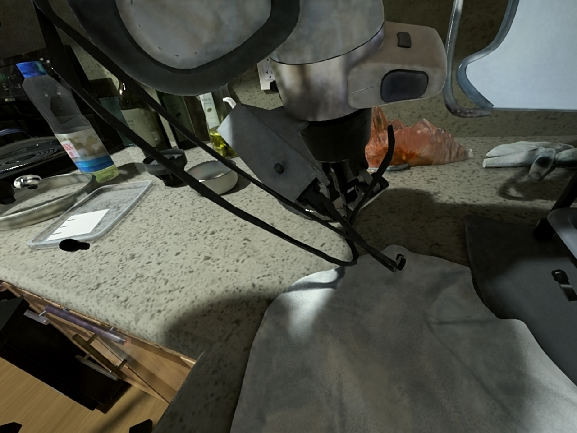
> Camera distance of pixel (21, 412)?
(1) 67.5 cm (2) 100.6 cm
2
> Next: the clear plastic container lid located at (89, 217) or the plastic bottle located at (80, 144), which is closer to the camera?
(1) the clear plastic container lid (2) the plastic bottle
1
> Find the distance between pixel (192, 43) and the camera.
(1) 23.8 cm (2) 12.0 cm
2
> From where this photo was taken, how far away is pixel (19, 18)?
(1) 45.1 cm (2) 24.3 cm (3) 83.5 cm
3
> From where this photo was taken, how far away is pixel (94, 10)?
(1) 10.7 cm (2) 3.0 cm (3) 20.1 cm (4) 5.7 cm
1
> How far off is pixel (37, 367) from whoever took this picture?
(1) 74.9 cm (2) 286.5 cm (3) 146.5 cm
1
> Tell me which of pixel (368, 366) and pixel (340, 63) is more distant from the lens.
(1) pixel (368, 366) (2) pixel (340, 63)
1
